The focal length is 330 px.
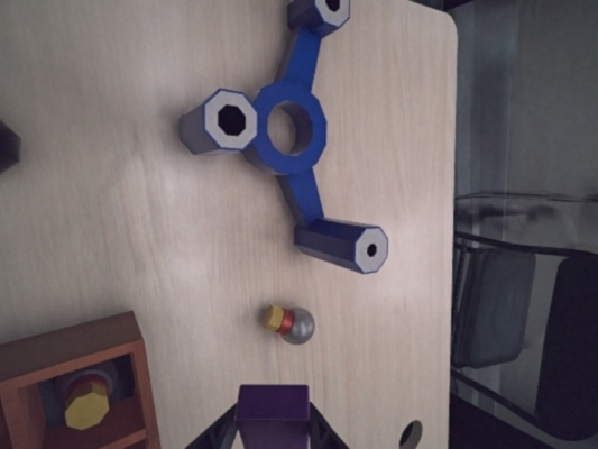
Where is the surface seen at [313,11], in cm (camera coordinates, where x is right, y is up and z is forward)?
(1.1, 16.4, 25.1)

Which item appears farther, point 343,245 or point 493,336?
point 493,336

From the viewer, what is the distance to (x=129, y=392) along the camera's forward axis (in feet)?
0.760

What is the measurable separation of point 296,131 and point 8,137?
7.72 inches

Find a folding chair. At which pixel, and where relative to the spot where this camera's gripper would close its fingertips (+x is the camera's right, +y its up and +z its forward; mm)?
[585, 341], offset (652, -198, 613)

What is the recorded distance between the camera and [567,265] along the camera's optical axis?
0.774 m

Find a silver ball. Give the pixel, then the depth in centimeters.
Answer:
[297, 318], 28.8 centimeters

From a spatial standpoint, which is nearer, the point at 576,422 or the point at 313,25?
the point at 313,25

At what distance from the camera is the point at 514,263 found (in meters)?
1.039

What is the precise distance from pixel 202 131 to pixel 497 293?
3.545 feet

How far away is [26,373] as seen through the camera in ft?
0.557

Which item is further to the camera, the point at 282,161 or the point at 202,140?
the point at 282,161

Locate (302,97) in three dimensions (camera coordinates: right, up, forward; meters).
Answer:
(0.003, 0.103, 0.264)

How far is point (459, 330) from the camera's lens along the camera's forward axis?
0.984 metres

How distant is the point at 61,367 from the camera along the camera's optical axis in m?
0.177

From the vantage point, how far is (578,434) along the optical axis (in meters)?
0.713

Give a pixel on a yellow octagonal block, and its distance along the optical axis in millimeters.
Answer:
(93, 404), 188 millimeters

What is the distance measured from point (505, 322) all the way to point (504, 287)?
12.1 centimetres

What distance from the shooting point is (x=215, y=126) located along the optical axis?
197 millimetres

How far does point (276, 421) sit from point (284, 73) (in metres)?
0.243
